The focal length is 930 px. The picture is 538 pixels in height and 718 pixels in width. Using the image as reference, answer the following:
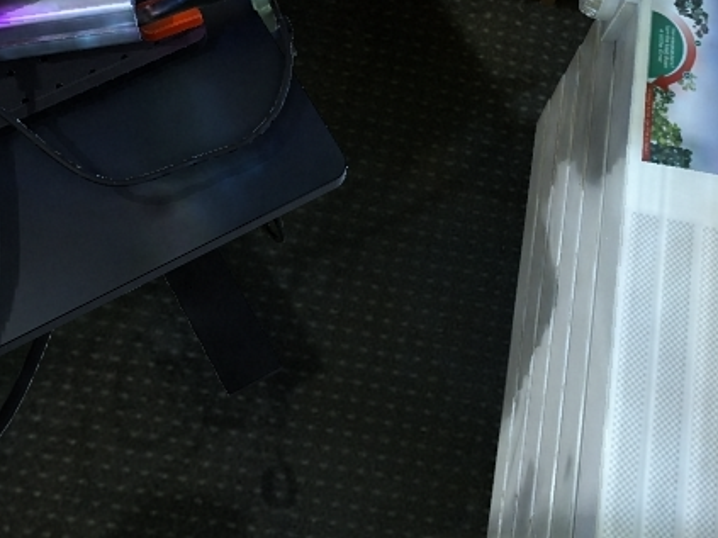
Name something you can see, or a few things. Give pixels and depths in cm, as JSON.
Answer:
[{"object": "thin black cable", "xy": [158, 173], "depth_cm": 64.2}]

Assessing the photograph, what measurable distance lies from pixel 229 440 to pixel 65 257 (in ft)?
2.45

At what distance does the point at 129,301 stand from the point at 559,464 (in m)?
0.75

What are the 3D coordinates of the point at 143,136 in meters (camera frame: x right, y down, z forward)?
(-0.156, -0.096, 0.680)

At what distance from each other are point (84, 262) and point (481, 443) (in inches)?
33.56

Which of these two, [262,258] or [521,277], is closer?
[521,277]

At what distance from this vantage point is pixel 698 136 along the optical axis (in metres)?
0.86

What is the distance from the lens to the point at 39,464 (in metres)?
1.33

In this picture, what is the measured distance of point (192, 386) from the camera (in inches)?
53.97

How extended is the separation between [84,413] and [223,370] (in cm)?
22.3

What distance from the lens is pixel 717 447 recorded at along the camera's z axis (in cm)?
77.5

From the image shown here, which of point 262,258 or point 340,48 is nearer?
point 262,258

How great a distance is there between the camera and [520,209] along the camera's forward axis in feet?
4.87

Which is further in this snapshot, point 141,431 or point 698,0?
point 141,431

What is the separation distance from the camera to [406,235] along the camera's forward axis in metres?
1.46

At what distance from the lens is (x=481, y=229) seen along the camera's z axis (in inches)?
57.85

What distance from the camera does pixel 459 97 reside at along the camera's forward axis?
1.53 m

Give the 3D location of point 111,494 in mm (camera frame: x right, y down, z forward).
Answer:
(-344, 314, 1321)
